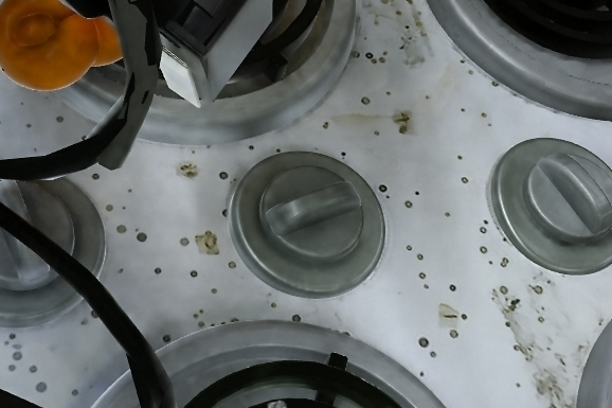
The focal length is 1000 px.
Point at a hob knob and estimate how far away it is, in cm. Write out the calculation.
Location: (301, 223)
Opposite edges: (264, 189), (359, 237)
Apparent size = sqrt((359 - 264)^2 + (237 - 189)^2) = 106 px
Real size ≈ 3.5 cm
Distance from the camera = focal length * real size / apparent size = 1000 * 3.5 / 106 = 33.0 cm
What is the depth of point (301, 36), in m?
0.361
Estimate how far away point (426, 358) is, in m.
0.325
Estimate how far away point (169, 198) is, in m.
0.337
